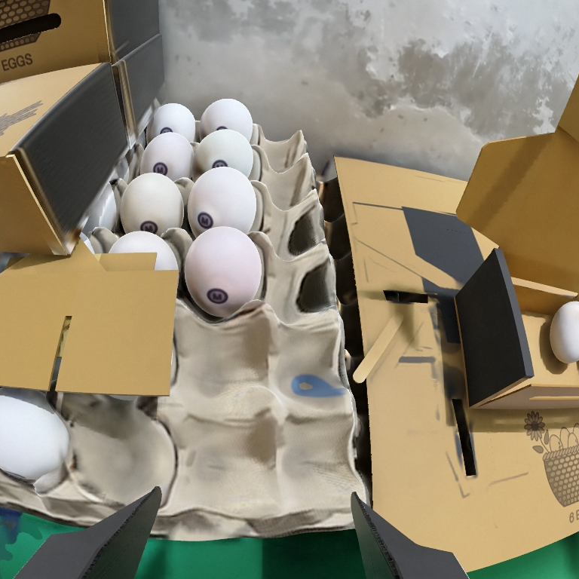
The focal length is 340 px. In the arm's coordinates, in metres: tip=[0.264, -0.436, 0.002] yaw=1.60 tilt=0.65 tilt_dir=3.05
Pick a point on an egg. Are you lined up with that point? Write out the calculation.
Egg: at (24, 431)
Going straight down, the gripper lands at: (250, 499)
Offset right in the image: about -0.093 m
Offset up in the image: about 0.013 m
Image right, in the arm's axes = (cos(yaw), sin(yaw)) = (cos(1.60), sin(1.60)) = (-0.029, 1.000)
Image up, in the arm's axes = (-sin(yaw), cos(yaw)) = (-1.000, -0.029)
Move = offset right * image right + offset up * image up = -0.093 * (-0.029, 1.000) + 0.013 * (-1.000, -0.029) = (-0.010, -0.093) m
Goal = tip + move = (0.264, -0.436) + (-0.010, -0.093) = (0.254, -0.529) m
Length of the move = sqrt((-0.010)^2 + (-0.093)^2) = 0.094 m
Lined up (within 0.02 m)? 0.094 >= 0.02, so no
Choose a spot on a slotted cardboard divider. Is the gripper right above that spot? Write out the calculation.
Slotted cardboard divider: at (1, 332)
Going straight down, the gripper lands at: (250, 499)
Offset right in the image: about -0.111 m
Offset up in the image: about 0.049 m
Image right, in the arm's axes = (cos(yaw), sin(yaw)) = (cos(1.60), sin(1.60)) = (-0.029, 1.000)
Image up, in the arm's axes = (-sin(yaw), cos(yaw)) = (-1.000, -0.029)
Move = offset right * image right + offset up * image up = -0.111 * (-0.029, 1.000) + 0.049 * (-1.000, -0.029) = (-0.046, -0.112) m
Goal = tip + move = (0.264, -0.436) + (-0.046, -0.112) = (0.218, -0.548) m
Length of the move = sqrt((-0.046)^2 + (-0.112)^2) = 0.121 m
Lined up (within 0.02 m)? 0.121 >= 0.02, so no
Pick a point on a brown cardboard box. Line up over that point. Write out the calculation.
Brown cardboard box: at (546, 232)
Going straight down, the gripper lands at: (250, 499)
Offset right in the image: about 0.190 m
Offset up in the image: about 0.135 m
Image right, in the arm's axes = (cos(yaw), sin(yaw)) = (cos(1.60), sin(1.60)) = (-0.029, 1.000)
Image up, in the arm's axes = (-sin(yaw), cos(yaw)) = (-1.000, -0.029)
Move = offset right * image right + offset up * image up = 0.190 * (-0.029, 1.000) + 0.135 * (-1.000, -0.029) = (-0.141, 0.186) m
Goal = tip + move = (0.264, -0.436) + (-0.141, 0.186) = (0.123, -0.250) m
Length of the move = sqrt((-0.141)^2 + 0.186^2) = 0.233 m
Lined up already (within 0.02 m)? 0.233 >= 0.02, so no
